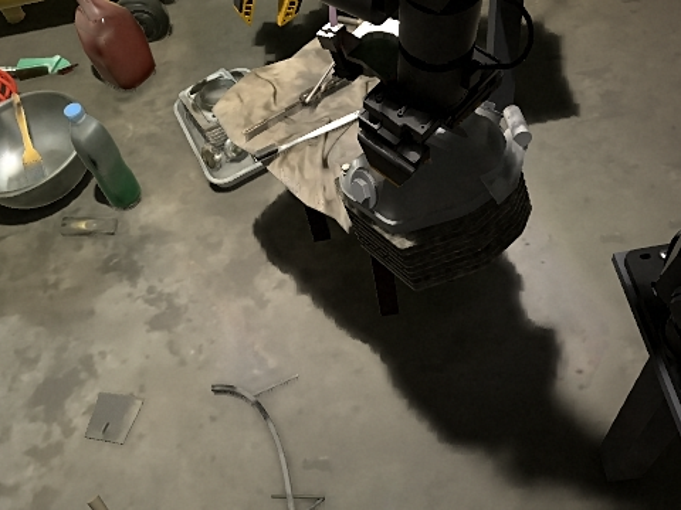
Work out how far the small transparent block @ 108,224 is from the camera's viewpoint. Round it. It's roughly 50 in from the lens.
What distance separates the yellow paint brush @ 31,160 from the camera? Round it. I'd say 53 in.
What's the camera's distance to the grey square @ 105,421? Round it. Depth: 42 in.
How far is the bottle @ 92,133 from where the picture was taken? Round it. 45 in or so.
Quick one: depth of the spot at pixel 358,64? Round it. I'd estimate 24 in.
